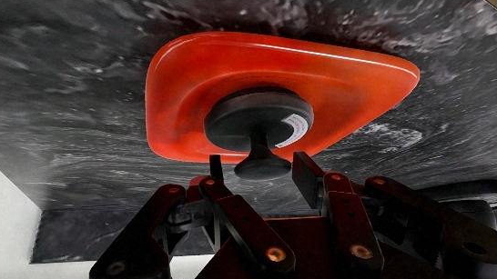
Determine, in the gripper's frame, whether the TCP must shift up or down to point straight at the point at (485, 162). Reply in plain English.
To aim directly at the point at (485, 162), the end effector must shift, in its own frame, down.
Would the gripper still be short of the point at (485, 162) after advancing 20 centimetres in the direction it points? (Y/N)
N.
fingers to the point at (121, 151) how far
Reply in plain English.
The point at (121, 151) lies roughly 13.5 centimetres from the fingertips.
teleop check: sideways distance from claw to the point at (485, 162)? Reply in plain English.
Measured left/right from the fingertips, the point at (485, 162) sits 33.2 centimetres to the right.
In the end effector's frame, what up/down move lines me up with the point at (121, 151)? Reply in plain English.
The TCP, moving up or down in gripper coordinates to center on the point at (121, 151), needs to go 1.5 centimetres down.
